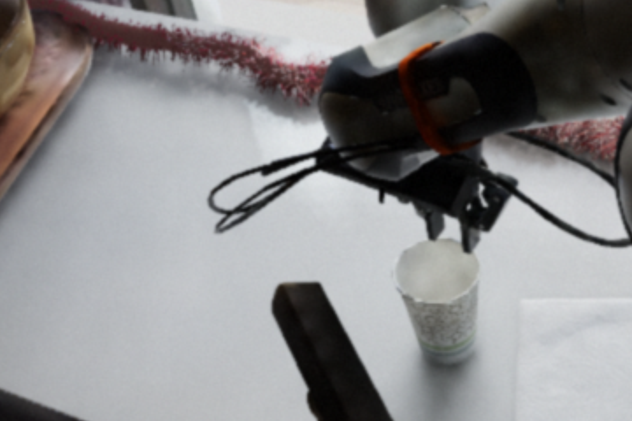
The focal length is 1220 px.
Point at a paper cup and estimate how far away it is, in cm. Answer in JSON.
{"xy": [448, 323], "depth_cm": 120.6}
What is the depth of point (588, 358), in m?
1.233
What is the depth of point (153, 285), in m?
1.428
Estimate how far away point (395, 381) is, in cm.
126.4
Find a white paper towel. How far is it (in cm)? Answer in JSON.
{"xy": [629, 406], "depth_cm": 118.5}
